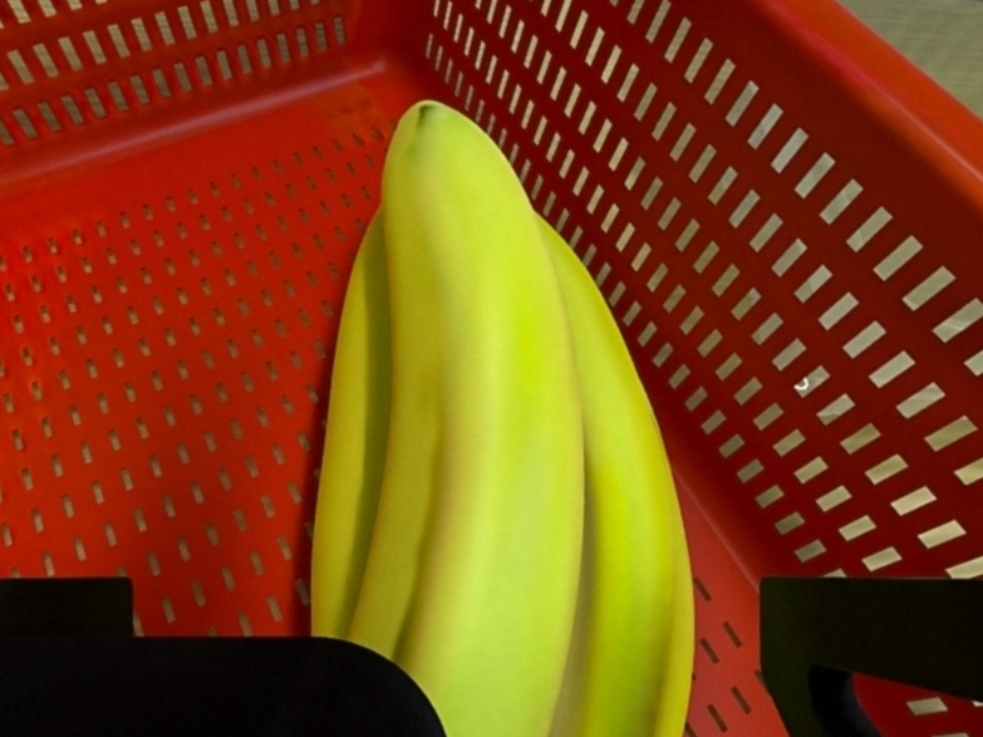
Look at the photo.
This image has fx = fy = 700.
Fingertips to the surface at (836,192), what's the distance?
The gap is 10.5 cm.

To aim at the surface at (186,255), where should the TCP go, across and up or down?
Go 8.5 cm to the left and 6.0 cm up.

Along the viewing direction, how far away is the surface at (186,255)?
The depth is 22.0 cm.

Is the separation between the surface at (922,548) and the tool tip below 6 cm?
No

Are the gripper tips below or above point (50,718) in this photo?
In the photo, the gripper tips are above point (50,718).

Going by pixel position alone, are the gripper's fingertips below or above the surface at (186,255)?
In the image, the gripper's fingertips are below the surface at (186,255).

